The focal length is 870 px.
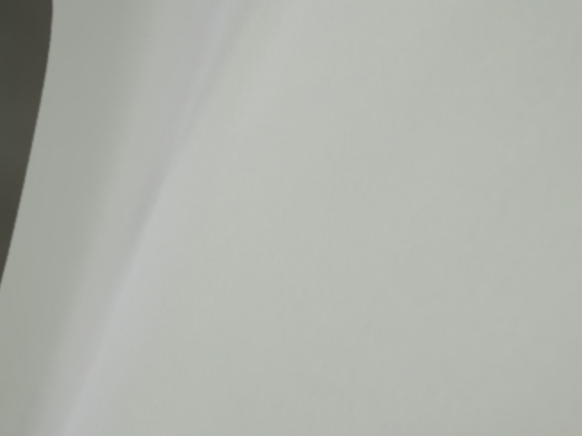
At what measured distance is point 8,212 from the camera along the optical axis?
93.3 centimetres

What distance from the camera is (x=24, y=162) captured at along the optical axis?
0.948m

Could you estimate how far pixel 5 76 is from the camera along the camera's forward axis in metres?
0.951

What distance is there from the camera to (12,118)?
0.949 m

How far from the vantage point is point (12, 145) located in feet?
3.101

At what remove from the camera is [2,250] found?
925 millimetres

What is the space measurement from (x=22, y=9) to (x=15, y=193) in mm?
209

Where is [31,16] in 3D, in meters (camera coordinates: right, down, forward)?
(-0.292, -0.226, 0.974)

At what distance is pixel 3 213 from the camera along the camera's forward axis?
93.1cm

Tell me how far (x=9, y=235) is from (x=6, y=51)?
204 millimetres

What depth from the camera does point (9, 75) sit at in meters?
0.954

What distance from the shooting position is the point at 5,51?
955 millimetres

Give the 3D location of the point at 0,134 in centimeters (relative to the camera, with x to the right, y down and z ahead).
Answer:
(-31.6, -9.0, 94.1)

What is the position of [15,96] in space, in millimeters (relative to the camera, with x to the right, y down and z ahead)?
(-304, -133, 954)
